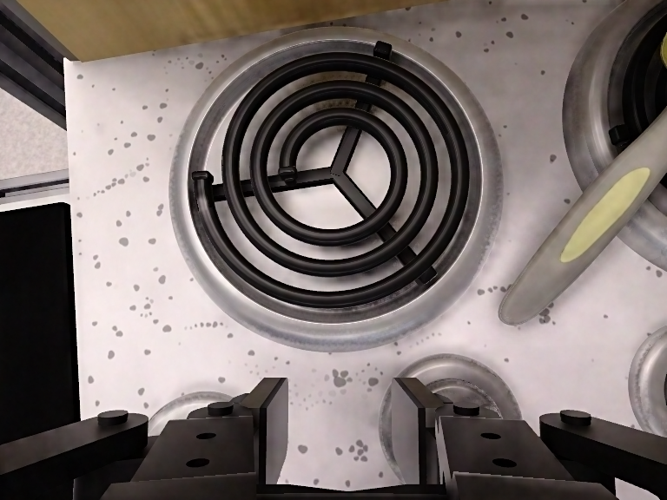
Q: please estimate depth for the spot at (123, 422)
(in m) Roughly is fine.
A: 0.08 m
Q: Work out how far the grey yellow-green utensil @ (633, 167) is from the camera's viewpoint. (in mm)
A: 154 mm
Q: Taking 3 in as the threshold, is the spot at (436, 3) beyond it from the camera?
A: yes
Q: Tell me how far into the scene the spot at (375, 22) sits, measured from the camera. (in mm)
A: 191 mm
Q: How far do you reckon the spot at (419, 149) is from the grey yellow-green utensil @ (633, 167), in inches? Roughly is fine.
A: 3 in
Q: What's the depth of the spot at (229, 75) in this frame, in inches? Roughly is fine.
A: 7 in
